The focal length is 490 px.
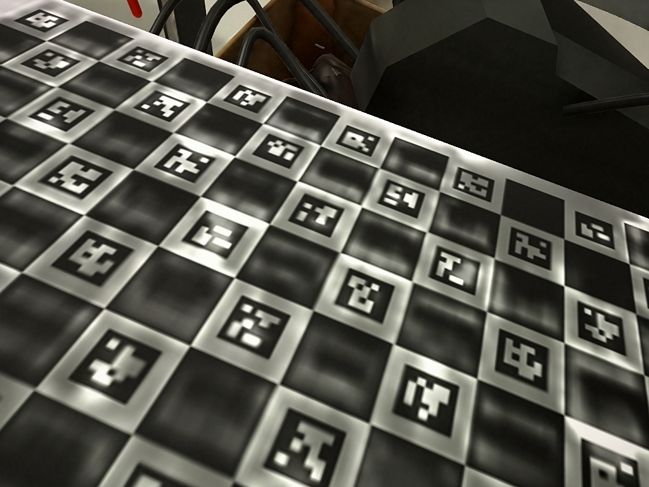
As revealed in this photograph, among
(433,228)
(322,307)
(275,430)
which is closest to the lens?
(275,430)

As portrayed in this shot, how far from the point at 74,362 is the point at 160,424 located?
21 mm

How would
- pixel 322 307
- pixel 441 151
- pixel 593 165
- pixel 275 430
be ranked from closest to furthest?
1. pixel 275 430
2. pixel 322 307
3. pixel 441 151
4. pixel 593 165

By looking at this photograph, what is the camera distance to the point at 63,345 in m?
0.10

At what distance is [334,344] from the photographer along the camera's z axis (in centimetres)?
10.7

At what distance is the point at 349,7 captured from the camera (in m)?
0.31

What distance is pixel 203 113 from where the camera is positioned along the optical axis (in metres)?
0.15

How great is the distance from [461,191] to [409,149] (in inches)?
0.91

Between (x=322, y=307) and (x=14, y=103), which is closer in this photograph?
(x=322, y=307)

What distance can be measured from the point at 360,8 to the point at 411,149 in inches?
7.39

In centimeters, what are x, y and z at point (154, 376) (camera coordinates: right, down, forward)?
(-3.3, 2.6, 9.5)

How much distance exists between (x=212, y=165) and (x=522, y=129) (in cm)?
14.4

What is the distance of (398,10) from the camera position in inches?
8.42

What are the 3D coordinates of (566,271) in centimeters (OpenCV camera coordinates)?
(6.7, 0.8, 13.8)

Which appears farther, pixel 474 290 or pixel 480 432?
pixel 474 290

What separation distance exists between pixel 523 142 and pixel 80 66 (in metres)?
0.18

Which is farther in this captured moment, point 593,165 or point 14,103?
point 593,165

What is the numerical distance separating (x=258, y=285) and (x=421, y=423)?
0.05 m

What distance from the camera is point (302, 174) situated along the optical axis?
14.3 cm

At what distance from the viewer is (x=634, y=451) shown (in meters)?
0.10

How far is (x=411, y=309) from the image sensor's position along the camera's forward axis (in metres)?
0.12

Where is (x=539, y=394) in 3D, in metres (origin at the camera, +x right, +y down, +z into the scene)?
(0.047, 0.033, 0.109)

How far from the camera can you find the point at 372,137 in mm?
163
